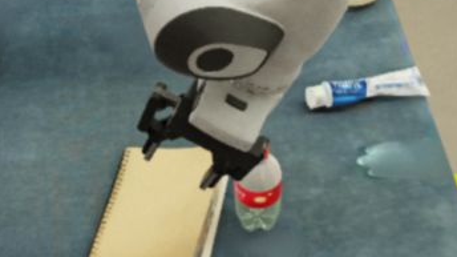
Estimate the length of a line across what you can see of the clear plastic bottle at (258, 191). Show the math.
Real size ≈ 5.5 cm
Opposite edges: (235, 191), (281, 191)
Size in pixels = 281 − 235 = 46 px
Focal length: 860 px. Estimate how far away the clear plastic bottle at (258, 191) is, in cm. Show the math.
Depth = focal length × real size ÷ size in pixels = 860 × 5.5 ÷ 46 = 102.8 cm
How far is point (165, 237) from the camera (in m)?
1.07
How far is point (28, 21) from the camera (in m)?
1.42
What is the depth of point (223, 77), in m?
0.75
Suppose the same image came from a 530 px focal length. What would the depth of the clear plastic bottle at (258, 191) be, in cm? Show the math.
Depth = focal length × real size ÷ size in pixels = 530 × 5.5 ÷ 46 = 63.4 cm
